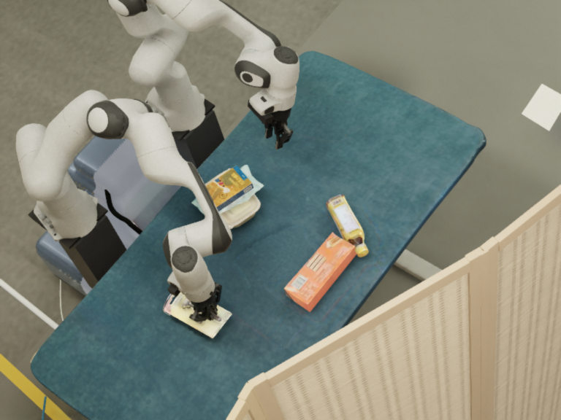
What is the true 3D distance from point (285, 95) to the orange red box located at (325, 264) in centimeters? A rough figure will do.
50 cm
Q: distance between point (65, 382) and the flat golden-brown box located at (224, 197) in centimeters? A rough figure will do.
71 cm
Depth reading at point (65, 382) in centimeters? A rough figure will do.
309 cm
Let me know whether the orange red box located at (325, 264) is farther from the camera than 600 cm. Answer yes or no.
no
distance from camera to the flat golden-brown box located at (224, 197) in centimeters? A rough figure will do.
319 cm
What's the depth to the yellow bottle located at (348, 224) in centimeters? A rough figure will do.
314 cm
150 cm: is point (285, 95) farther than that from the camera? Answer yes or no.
yes
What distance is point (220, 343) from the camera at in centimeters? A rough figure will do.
308 cm
